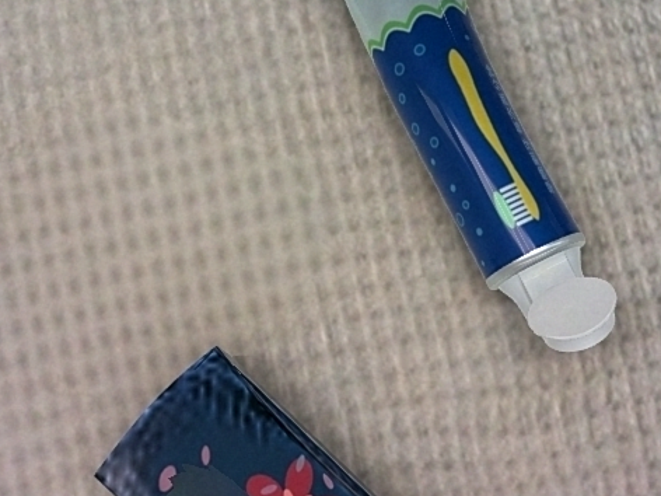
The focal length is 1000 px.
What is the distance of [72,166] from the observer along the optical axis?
39.1 cm

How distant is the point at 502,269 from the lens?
343 mm

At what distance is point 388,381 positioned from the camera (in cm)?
37.0

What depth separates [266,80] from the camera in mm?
391

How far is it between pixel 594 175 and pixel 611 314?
0.282 ft

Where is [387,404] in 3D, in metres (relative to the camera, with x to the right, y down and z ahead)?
(0.021, 0.058, 0.369)

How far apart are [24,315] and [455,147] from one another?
0.568ft

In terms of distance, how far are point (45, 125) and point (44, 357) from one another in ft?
0.29

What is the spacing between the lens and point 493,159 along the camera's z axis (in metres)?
0.34

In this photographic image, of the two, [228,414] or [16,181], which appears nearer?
[228,414]

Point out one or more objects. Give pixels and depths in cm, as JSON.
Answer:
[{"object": "toothpaste tube", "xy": [504, 222], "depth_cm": 34.1}]

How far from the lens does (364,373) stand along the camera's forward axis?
371 millimetres

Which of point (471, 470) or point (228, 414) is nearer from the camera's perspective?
point (228, 414)

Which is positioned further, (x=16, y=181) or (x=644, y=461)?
(x=16, y=181)

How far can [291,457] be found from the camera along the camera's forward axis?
0.33 metres

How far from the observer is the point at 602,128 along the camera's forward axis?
37.9 cm

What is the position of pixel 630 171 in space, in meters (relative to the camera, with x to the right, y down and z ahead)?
(0.114, -0.029, 0.375)

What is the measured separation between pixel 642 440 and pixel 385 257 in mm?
117
